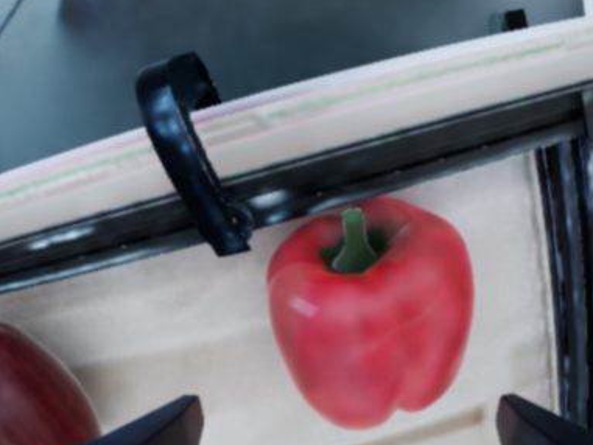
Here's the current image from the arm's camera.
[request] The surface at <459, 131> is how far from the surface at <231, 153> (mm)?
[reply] I'd say 92mm.
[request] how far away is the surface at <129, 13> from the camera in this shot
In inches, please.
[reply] It's roughly 37.1in from the lens.
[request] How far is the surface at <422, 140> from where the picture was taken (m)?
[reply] Roughly 0.185m from the viewpoint.
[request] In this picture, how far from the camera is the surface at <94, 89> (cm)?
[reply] Close to 99.0cm.
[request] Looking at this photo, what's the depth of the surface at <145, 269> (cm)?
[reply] The depth is 21.9cm.
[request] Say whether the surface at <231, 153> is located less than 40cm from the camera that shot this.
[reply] Yes
